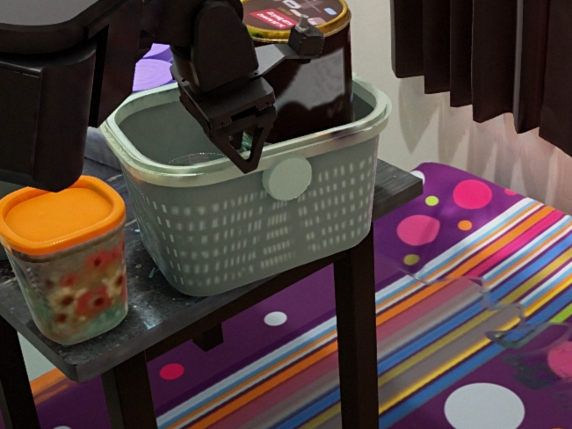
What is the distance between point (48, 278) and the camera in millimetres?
1035

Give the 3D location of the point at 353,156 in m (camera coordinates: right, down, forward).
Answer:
(0.072, -0.062, 1.125)

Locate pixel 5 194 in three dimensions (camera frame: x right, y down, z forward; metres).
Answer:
(-0.307, -0.022, 1.187)

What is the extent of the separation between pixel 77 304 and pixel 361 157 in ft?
1.079

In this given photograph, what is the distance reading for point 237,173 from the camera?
1.056 metres

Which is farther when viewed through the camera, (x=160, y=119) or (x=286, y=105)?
(x=160, y=119)

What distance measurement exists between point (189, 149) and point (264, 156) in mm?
207

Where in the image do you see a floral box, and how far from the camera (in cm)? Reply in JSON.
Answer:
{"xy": [89, 270], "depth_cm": 105.0}

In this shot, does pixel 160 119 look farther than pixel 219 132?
Yes

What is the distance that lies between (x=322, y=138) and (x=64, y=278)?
289 millimetres

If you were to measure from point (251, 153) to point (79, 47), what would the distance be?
384 millimetres

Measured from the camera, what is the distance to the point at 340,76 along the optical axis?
112.3 centimetres

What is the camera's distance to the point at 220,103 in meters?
0.949

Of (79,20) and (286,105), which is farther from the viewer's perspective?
(286,105)

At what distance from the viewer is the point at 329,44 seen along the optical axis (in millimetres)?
1091

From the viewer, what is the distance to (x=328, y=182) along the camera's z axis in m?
1.130

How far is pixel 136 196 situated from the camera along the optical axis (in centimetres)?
114.6

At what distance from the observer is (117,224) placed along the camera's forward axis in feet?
3.428
